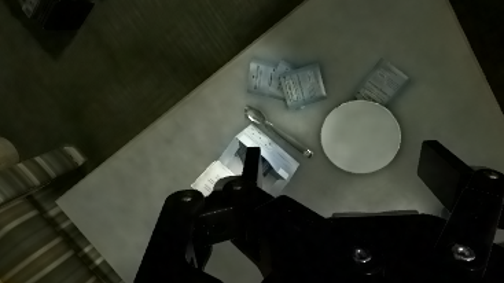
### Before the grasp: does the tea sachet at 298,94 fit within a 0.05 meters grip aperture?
No

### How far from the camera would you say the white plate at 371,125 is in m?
Roughly 0.534 meters.

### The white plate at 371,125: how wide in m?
About 0.140 meters, judging by the image.

